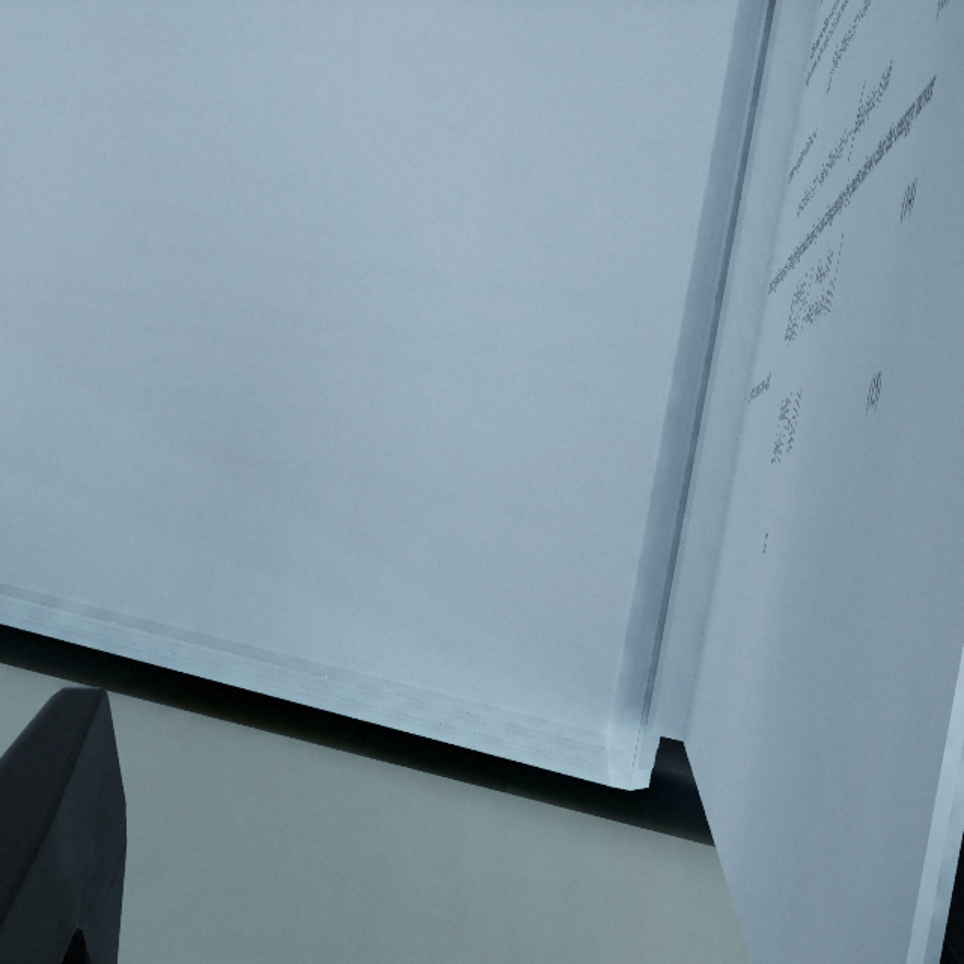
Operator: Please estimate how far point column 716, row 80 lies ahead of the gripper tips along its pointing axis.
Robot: Point column 716, row 80 is 15.7 cm ahead.
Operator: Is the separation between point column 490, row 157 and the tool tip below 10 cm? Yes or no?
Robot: No.
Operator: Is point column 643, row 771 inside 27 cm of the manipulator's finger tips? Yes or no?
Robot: Yes.
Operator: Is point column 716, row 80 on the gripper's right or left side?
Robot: Going by the photo, right.
